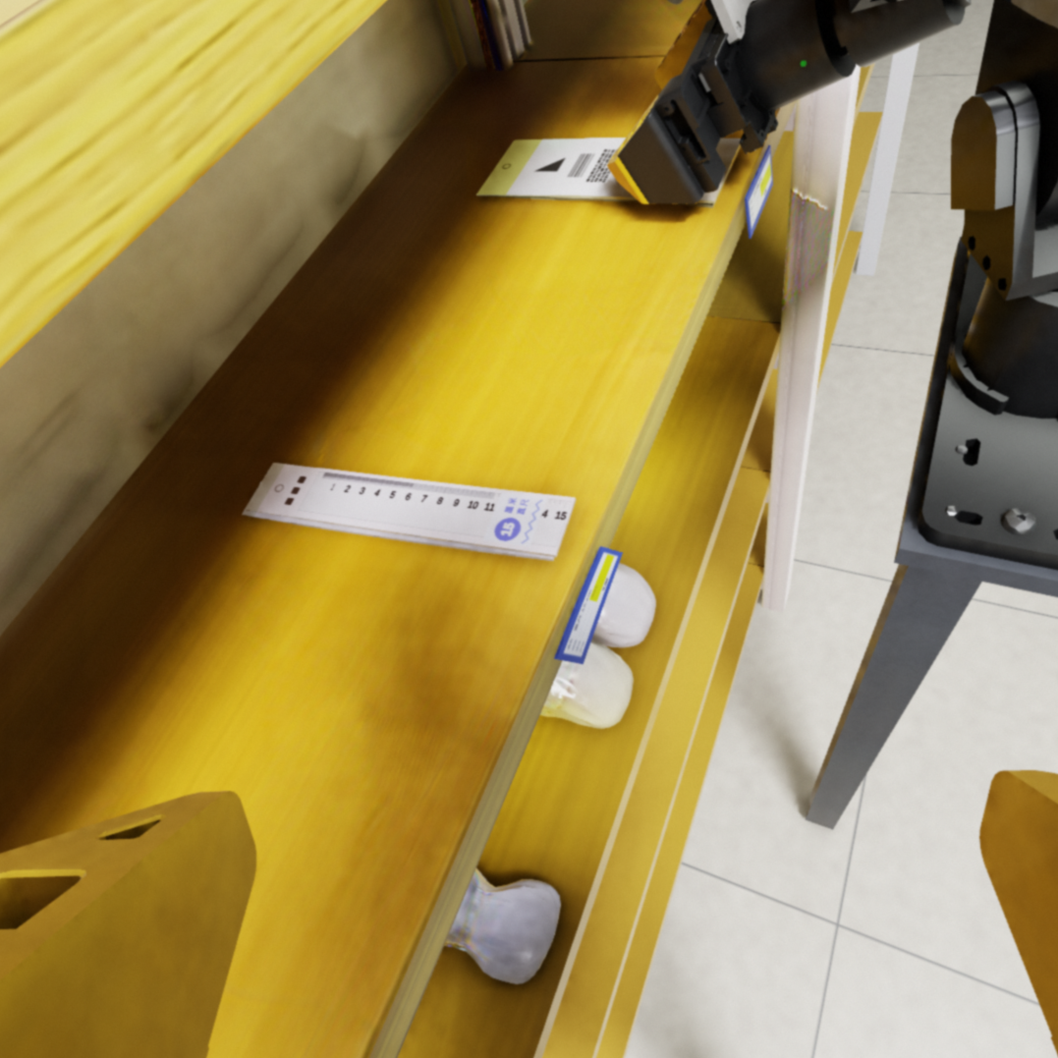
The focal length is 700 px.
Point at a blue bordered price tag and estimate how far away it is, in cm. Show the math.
Pixel: (568, 649)
Opposite edges: (568, 661), (609, 548)
Span in the image = sqrt((609 - 568)**2 + (661 - 548)**2) = 120 px
Actual span ~ 6.2 cm
Depth = focal length * actual span / span in the image = 700 * 6.2 / 120 = 36.2 cm
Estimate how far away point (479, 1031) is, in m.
0.488
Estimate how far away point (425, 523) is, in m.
0.372
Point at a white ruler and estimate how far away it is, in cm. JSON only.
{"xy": [509, 521], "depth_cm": 36.0}
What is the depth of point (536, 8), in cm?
71.1
